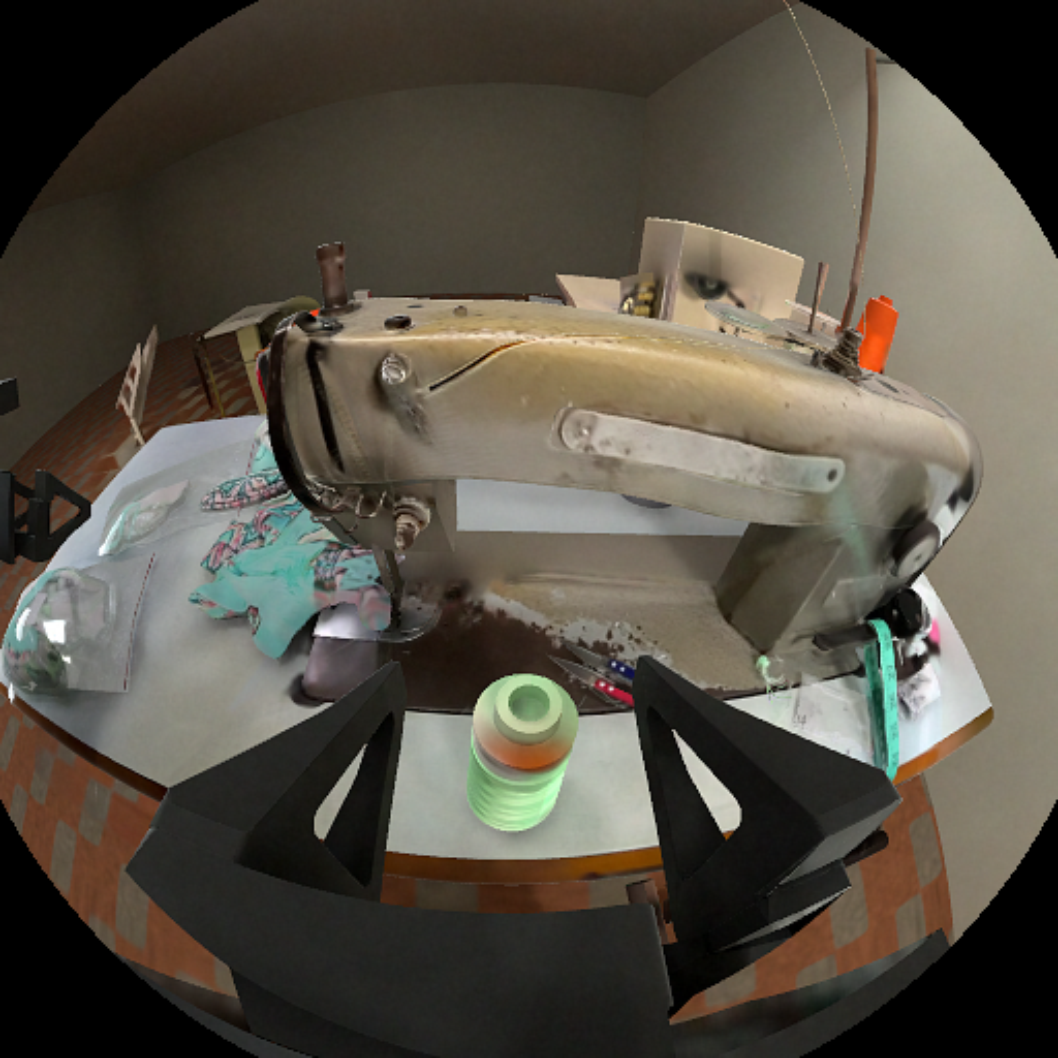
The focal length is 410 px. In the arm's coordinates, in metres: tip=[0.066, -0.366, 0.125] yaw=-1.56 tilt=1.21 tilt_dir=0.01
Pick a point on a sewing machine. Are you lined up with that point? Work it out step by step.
Sewing machine: pixel (666, 432)
Going straight down, the gripper lands at: (516, 718)
Error right in the picture ≈ 0.062 m
Error up in the picture ≈ 0.092 m
Picture right, in the arm's axes = (cos(yaw), sin(yaw)) = (cos(-1.56), sin(-1.56)) = (0.011, -1.000)
Picture up, in the arm's axes = (-sin(yaw), cos(yaw)) = (1.000, 0.011)
Move = error right * picture right + error up * picture up = 0.062 * (0.011, -1.000) + 0.092 * (1.000, 0.011) = (0.093, -0.061) m
Goal = tip + move = (0.066, -0.366) + (0.093, -0.061) = (0.159, -0.427) m
Distance to move = sqrt(0.093^2 + (-0.061)^2) = 0.111 m
Lined up (within 0.02 m)? 0.111 >= 0.02, so no
